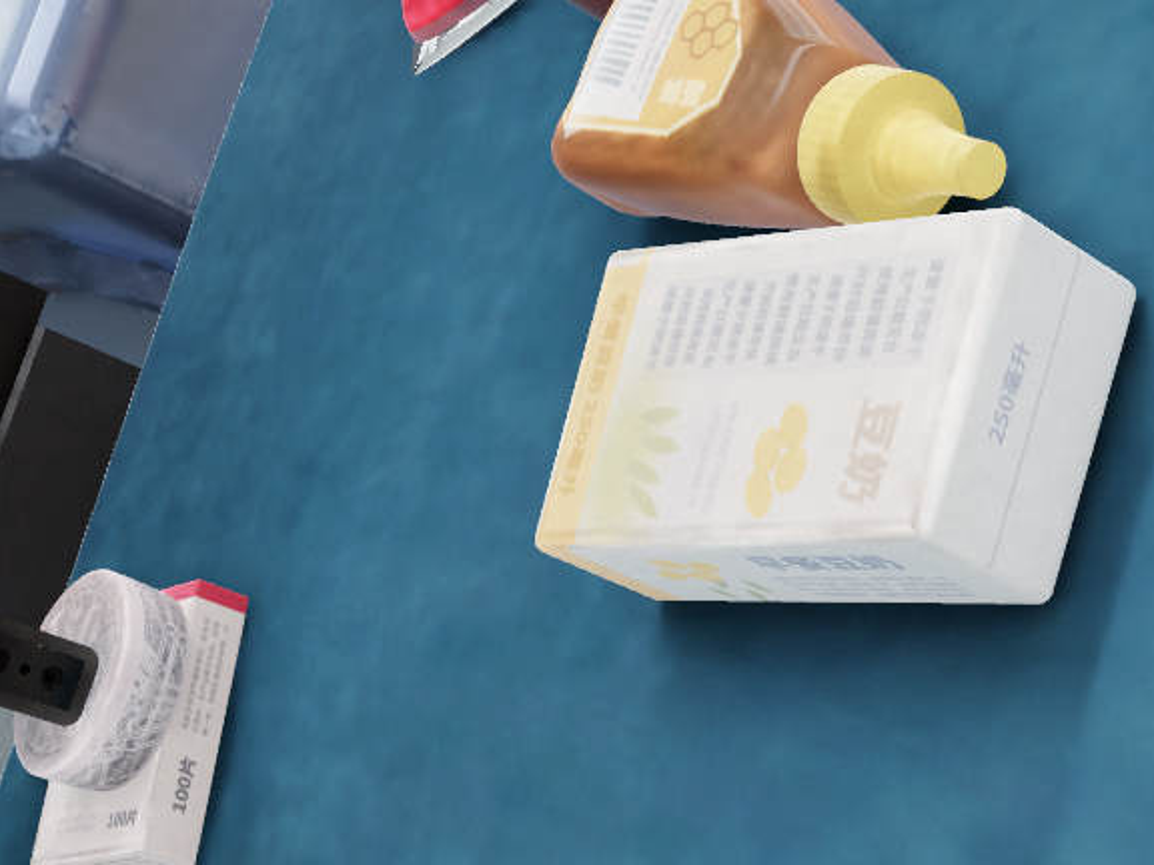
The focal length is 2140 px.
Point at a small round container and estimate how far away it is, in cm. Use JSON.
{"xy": [143, 735], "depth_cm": 60.4}
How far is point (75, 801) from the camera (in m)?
0.636
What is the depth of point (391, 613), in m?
0.577
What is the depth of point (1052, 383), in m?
0.400
